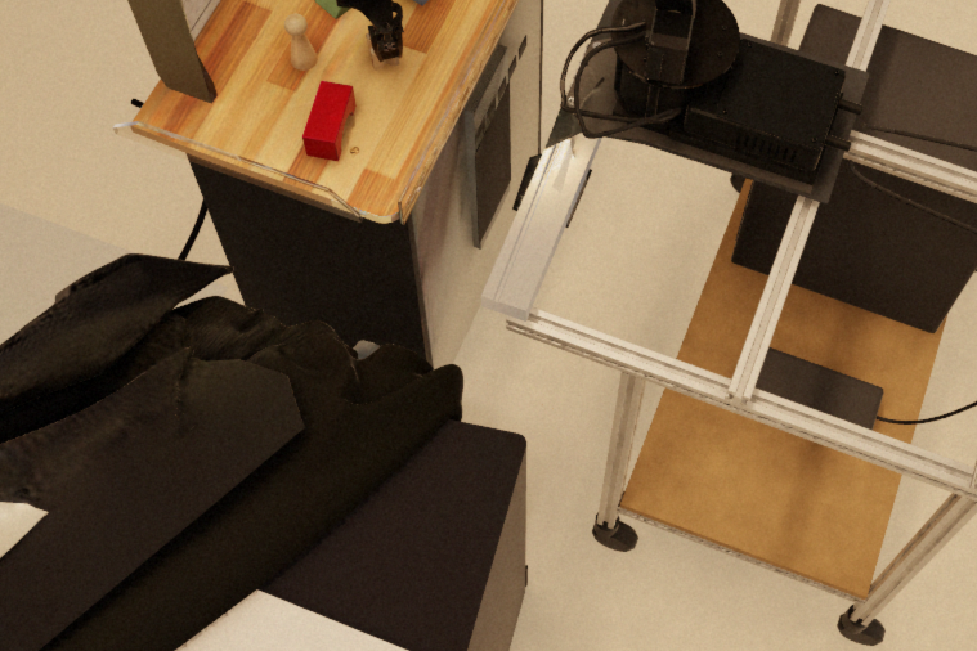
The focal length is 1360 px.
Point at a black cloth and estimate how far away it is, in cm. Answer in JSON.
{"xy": [151, 497], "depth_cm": 104.2}
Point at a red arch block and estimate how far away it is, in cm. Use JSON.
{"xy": [322, 125], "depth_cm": 117.8}
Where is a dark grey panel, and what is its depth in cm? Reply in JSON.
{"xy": [487, 171], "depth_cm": 146.6}
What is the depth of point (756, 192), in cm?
144.4
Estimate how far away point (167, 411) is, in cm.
107.2
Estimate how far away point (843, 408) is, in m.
1.478
